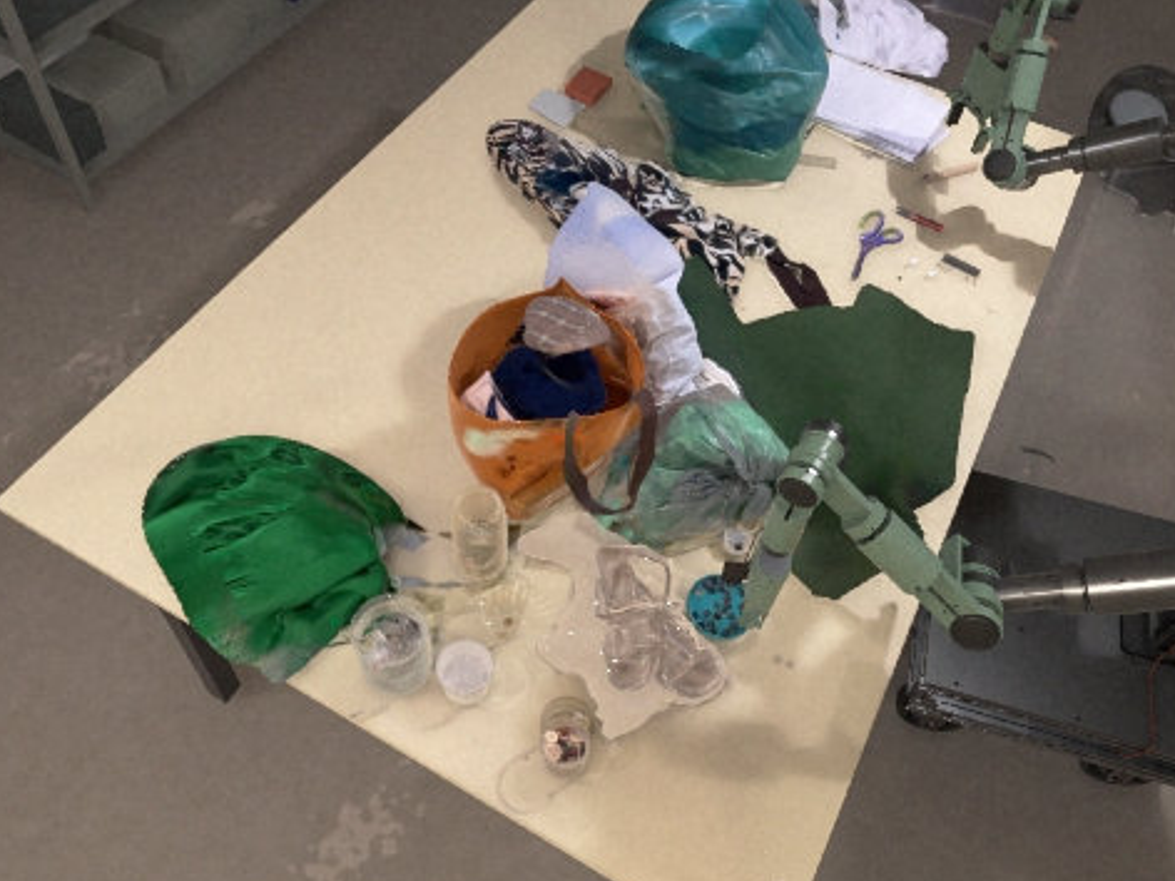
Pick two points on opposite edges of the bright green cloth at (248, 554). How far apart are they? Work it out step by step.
True size: about 32.0 cm
Edge pixels: (182, 608), (356, 468)
Apparent size = sqrt((356 - 182)^2 + (608 - 468)^2) = 223 px
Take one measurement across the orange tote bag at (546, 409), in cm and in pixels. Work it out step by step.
True size: about 28.1 cm
Edge pixels: (455, 440), (644, 377)
Apparent size = sqrt((644 - 455)^2 + (440 - 377)^2) = 199 px
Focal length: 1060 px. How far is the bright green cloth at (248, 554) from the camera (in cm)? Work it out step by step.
Distance = focal length * true size / apparent size = 1060 * 32.0 / 223 = 152.1 cm
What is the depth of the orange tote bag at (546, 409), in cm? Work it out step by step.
Distance = focal length * true size / apparent size = 1060 * 28.1 / 199 = 149.7 cm
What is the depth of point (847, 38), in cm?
252.8
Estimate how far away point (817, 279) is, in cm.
199.7
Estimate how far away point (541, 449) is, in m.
1.466
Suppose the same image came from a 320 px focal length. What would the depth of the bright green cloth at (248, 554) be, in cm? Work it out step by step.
Distance = focal length * true size / apparent size = 320 * 32.0 / 223 = 45.9 cm
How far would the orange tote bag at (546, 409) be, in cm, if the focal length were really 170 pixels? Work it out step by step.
Distance = focal length * true size / apparent size = 170 * 28.1 / 199 = 24.0 cm
